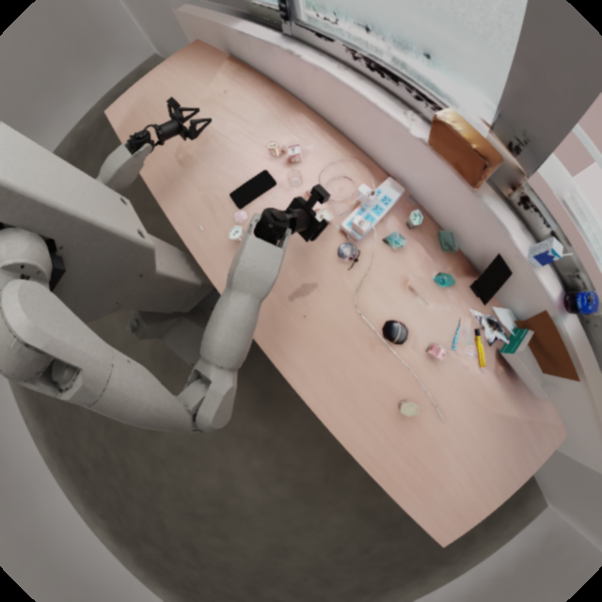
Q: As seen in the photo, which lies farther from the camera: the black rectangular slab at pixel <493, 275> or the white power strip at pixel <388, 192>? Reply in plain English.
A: The white power strip is farther.
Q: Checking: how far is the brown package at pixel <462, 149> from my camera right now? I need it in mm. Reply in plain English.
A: I'd estimate 504 mm.
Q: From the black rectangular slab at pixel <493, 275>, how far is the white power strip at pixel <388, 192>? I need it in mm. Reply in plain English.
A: The distance is about 389 mm.
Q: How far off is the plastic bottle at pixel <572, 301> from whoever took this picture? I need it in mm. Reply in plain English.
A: Maybe 446 mm.
